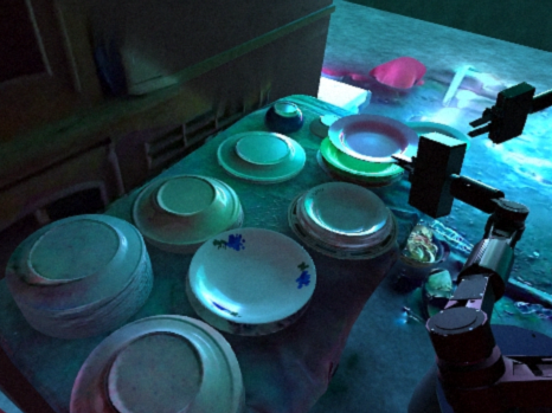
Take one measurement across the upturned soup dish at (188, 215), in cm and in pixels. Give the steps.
Real span ≈ 24.3 cm
Opposite edges: (130, 209), (240, 209)
Span in pixels = 240 - 130 = 110 px
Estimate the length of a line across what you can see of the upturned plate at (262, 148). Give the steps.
Real span ≈ 24.3 cm
Opposite edges: (217, 155), (305, 155)
Span in pixels = 305 - 217 = 88 px
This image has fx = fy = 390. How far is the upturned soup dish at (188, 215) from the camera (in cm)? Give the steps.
Distance from the camera = focal length × real span / span in pixels = 390 × 24.3 / 110 = 86.2 cm
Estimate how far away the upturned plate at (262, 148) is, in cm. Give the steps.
Distance from the camera = focal length × real span / span in pixels = 390 × 24.3 / 88 = 107.7 cm
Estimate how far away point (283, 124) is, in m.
1.181
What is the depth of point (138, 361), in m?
0.563
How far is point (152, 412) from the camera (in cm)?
51.3
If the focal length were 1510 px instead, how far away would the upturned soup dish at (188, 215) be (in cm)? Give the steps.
Distance from the camera = focal length × real span / span in pixels = 1510 × 24.3 / 110 = 333.6 cm
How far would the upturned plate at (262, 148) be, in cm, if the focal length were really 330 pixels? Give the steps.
Distance from the camera = focal length × real span / span in pixels = 330 × 24.3 / 88 = 91.1 cm
